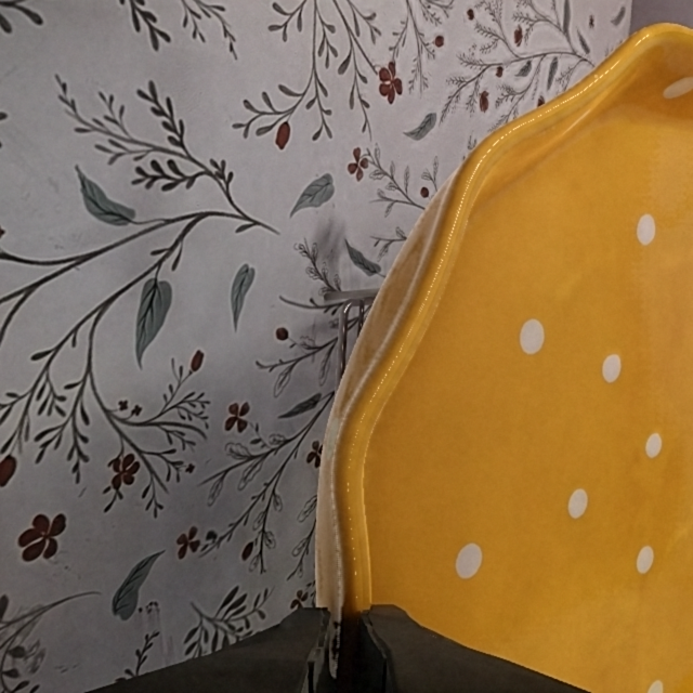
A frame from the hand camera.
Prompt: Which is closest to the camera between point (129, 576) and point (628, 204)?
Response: Point (628, 204).

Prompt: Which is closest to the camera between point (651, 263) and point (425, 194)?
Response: Point (651, 263).

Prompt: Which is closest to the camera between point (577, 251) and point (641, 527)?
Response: Point (577, 251).

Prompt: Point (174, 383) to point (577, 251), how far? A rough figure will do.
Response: 18 centimeters.

